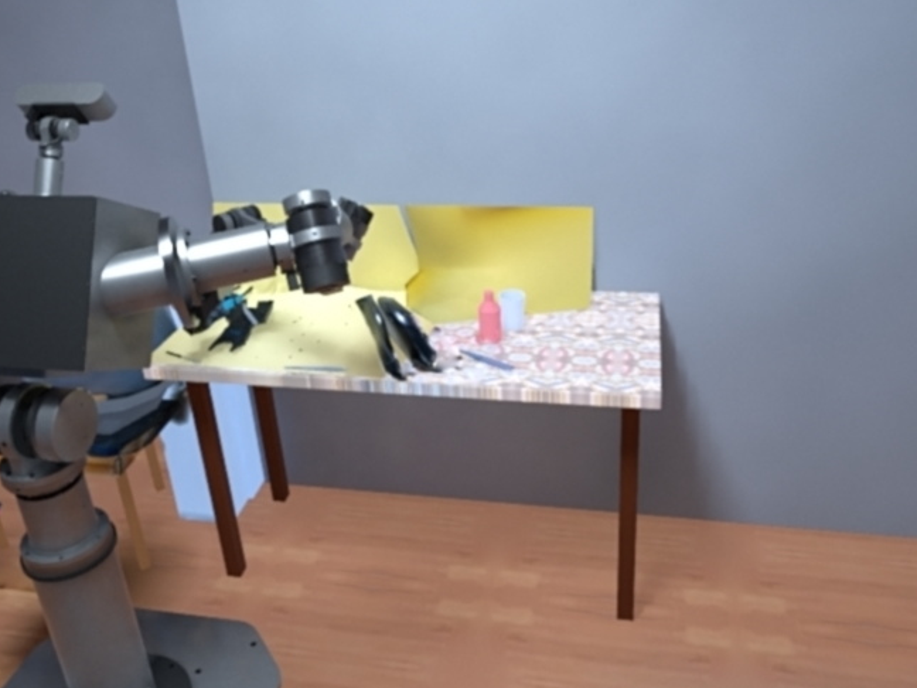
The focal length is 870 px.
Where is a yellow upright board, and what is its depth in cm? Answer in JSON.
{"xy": [453, 248], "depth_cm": 220.1}
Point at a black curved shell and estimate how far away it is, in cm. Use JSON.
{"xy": [385, 324], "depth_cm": 196.9}
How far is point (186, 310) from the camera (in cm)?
122.5
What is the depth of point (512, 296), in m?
2.030
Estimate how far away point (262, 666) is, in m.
1.636
